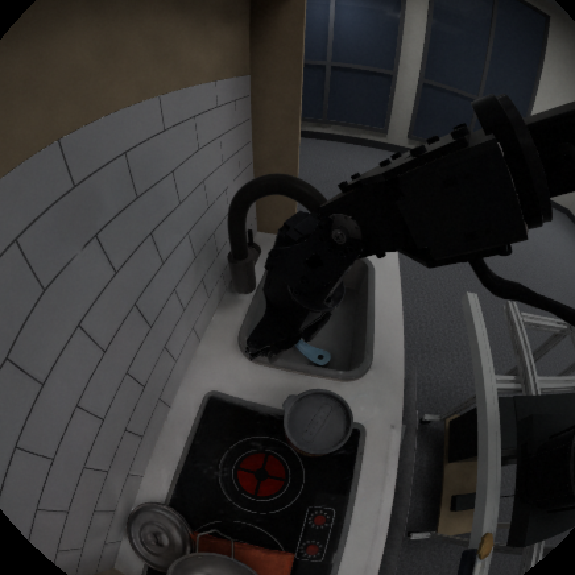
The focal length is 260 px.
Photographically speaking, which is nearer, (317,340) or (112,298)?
(112,298)

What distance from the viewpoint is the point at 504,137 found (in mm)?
44

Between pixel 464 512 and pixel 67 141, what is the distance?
1.165 metres

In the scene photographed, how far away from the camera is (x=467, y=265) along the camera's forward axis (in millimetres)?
1379

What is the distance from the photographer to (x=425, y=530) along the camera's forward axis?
1.716 ft

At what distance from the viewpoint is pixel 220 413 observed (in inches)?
10.74

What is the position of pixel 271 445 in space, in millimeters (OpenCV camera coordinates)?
(-19, 174, 251)

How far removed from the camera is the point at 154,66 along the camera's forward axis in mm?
130

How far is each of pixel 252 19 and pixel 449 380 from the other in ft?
4.166

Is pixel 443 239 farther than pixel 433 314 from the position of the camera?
No

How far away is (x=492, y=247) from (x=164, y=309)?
0.263m

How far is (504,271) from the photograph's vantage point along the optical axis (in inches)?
53.36

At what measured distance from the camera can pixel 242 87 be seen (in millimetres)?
273

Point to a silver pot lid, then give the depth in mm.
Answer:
(153, 530), 162 mm

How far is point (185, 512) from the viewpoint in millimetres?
190

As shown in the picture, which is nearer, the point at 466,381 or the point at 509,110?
the point at 509,110

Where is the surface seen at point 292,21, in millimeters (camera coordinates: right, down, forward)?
(2, -343, 209)

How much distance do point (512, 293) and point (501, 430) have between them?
732 millimetres
